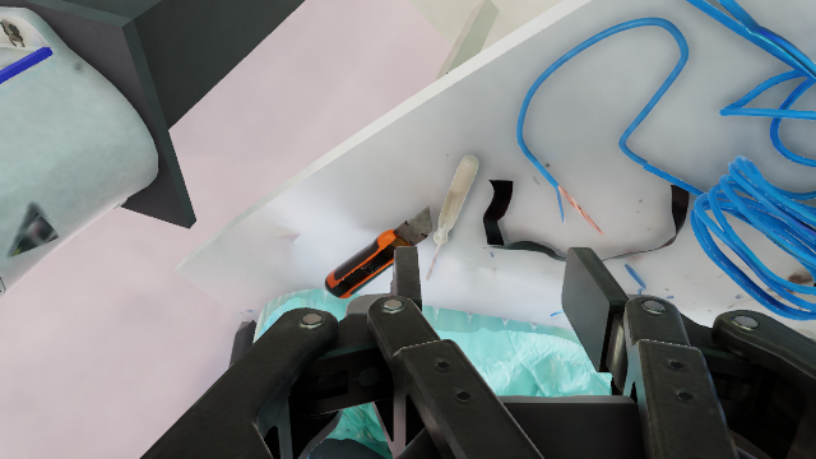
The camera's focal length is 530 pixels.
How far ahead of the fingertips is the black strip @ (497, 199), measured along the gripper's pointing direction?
0.192 m from the fingertips.
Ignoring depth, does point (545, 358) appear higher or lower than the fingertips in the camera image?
Point (545, 358) is lower in the camera image.
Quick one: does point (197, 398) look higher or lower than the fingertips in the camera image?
Point (197, 398) is lower in the camera image.
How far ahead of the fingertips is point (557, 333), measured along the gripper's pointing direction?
0.222 m from the fingertips.
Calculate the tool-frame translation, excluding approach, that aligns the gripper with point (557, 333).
The sideways and vertical offset from the gripper's axis to point (557, 333) is 0.101 m right and 0.164 m down.
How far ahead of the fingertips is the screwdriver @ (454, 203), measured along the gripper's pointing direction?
0.193 m from the fingertips.
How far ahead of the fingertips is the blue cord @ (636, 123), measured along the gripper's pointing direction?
0.137 m from the fingertips.
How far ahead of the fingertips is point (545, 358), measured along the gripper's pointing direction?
0.208 m from the fingertips.
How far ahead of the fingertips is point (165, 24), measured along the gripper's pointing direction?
0.355 m from the fingertips.
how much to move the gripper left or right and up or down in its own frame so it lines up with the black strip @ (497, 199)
It's 0.038 m right and 0.038 m down in the gripper's frame.
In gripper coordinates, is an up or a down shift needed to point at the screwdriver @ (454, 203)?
The gripper should go down.
